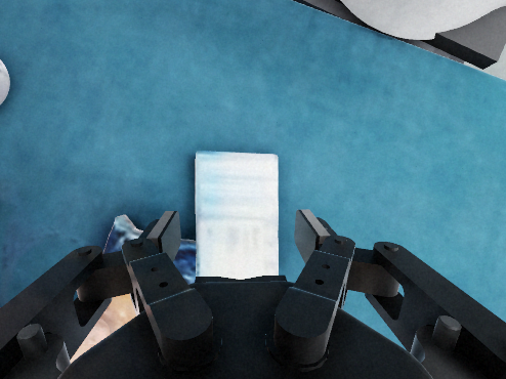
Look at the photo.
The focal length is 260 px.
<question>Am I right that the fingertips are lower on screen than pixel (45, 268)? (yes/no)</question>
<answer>No.</answer>
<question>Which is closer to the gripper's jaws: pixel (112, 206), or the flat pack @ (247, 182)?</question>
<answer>flat pack @ (247, 182)</answer>
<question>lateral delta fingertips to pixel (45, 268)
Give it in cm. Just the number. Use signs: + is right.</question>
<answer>-14</answer>
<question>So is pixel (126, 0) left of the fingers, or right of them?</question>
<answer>left</answer>
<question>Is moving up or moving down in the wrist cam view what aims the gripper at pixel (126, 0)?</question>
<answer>up</answer>
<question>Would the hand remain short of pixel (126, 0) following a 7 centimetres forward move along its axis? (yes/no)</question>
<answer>Yes.</answer>
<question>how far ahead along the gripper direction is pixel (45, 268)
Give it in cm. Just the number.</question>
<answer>2</answer>
